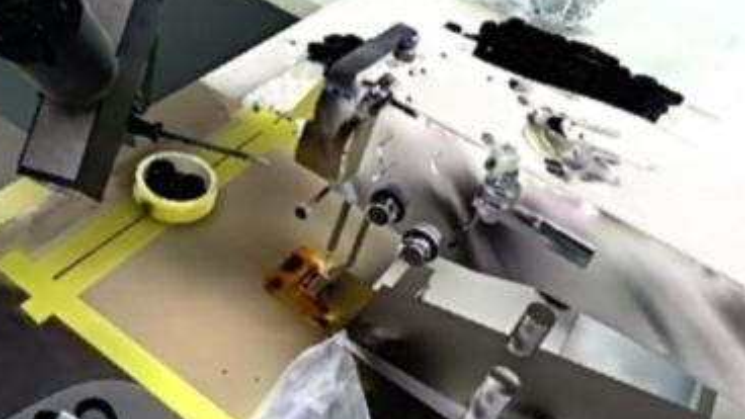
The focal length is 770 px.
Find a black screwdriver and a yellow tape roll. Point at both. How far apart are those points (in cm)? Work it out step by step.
Black screwdriver: pixel (136, 124), depth: about 68.6 cm
Yellow tape roll: pixel (193, 207), depth: about 79.0 cm
Gap across the image: about 9.1 cm
Depth gap = 79.0 - 68.6 = 10.4 cm
Distance = sqrt(gap across the image^2 + depth gap^2) = sqrt(9.1^2 + 10.4^2) = 13.8 cm
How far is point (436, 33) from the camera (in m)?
0.685
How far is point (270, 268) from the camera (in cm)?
77.5
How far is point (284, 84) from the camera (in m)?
1.038
